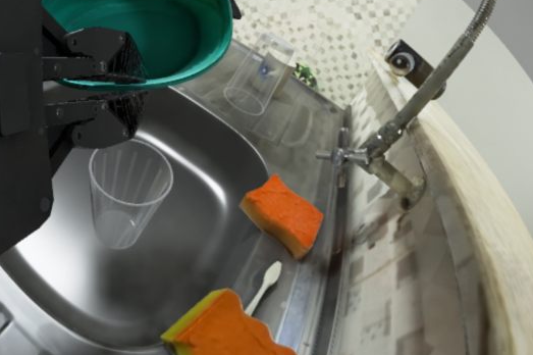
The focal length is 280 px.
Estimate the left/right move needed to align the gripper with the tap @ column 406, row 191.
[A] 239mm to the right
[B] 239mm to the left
A
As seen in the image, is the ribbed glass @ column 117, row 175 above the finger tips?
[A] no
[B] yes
A
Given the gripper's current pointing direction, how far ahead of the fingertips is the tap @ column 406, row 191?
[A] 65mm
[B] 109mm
A
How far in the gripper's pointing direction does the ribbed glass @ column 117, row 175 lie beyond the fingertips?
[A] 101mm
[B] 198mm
A
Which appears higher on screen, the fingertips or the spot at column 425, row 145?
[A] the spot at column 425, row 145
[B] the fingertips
B
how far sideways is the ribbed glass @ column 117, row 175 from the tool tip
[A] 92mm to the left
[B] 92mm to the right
A
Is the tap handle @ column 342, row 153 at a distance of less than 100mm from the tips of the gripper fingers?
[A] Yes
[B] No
B
